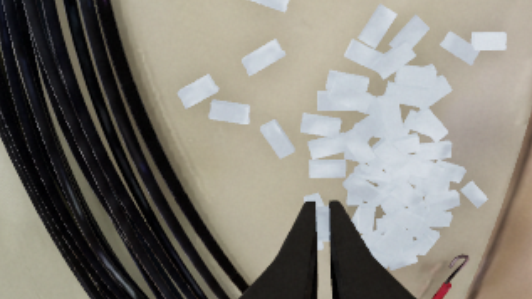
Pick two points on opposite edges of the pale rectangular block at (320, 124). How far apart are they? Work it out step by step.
Real size ≈ 1.4 cm
Edge pixels: (302, 122), (340, 128)
Size in the image = sqrt((340 - 302)^2 + (128 - 122)^2) = 38 px
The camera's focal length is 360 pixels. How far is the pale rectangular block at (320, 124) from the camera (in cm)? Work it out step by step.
Depth = focal length * real size / size in the image = 360 * 1.4 / 38 = 13.3 cm
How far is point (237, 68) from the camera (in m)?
0.123
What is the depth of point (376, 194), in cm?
13.7
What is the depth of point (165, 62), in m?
0.120
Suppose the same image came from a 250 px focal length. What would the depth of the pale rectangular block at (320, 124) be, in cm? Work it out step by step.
Depth = focal length * real size / size in the image = 250 * 1.4 / 38 = 9.2 cm
